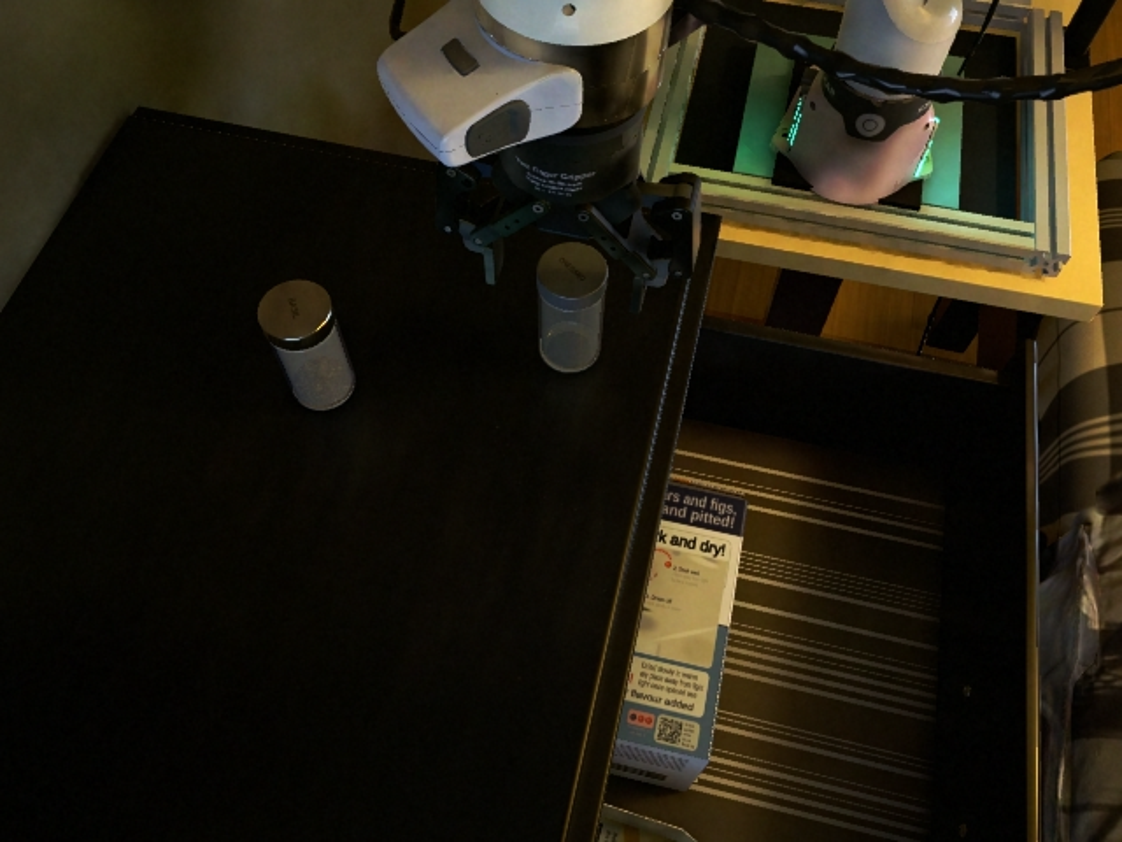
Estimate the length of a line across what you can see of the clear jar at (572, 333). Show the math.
Real span ~ 4.2 cm
Edge pixels: (538, 332), (601, 334)
Span in pixels = sqrt((601 - 538)**2 + (334 - 332)**2) = 63 px
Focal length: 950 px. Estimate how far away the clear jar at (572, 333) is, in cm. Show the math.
Distance = focal length * real span / span in pixels = 950 * 4.2 / 63 = 63.3 cm
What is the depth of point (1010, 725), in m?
0.60
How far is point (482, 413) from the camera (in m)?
0.65
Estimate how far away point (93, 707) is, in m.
0.55
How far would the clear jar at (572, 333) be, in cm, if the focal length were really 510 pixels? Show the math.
Distance = focal length * real span / span in pixels = 510 * 4.2 / 63 = 34.0 cm
